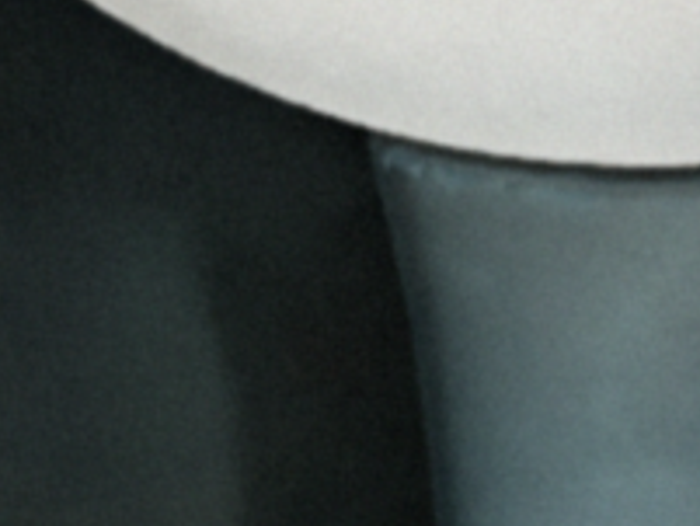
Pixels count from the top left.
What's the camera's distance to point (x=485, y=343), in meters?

0.111

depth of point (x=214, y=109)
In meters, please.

0.136

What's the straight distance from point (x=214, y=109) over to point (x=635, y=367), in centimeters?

4.1

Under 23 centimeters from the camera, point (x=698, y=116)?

Yes

